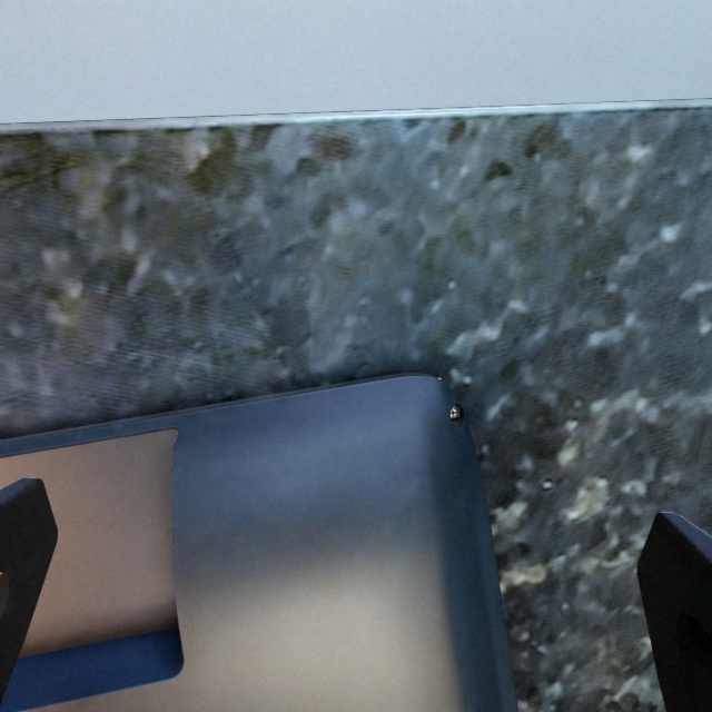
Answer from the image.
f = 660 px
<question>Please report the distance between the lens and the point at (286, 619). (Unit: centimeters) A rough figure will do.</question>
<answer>about 18 centimeters</answer>
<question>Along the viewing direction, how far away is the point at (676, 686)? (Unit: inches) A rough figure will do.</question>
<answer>about 4 inches</answer>
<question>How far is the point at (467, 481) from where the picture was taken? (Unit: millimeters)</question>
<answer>about 201 millimeters</answer>
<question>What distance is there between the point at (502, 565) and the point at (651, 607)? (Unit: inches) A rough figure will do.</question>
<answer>about 5 inches</answer>
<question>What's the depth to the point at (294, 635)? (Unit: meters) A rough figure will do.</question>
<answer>about 0.18 meters</answer>
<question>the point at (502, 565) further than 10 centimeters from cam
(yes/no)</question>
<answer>yes</answer>
